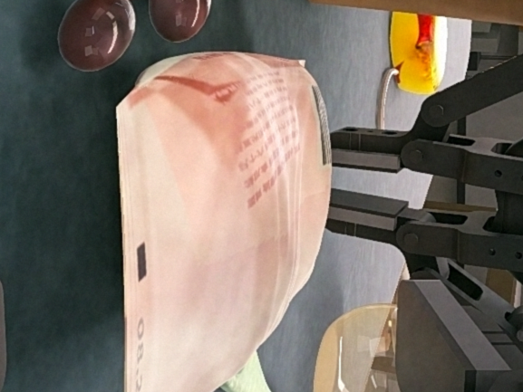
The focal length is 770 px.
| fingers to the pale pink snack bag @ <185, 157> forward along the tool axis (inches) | 1.8 |
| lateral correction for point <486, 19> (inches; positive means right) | 5.2 |
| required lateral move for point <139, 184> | left |
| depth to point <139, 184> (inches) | 7.2 |
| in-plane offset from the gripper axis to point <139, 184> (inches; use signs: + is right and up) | [-0.6, 0.7] |
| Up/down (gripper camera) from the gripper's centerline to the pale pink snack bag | up |
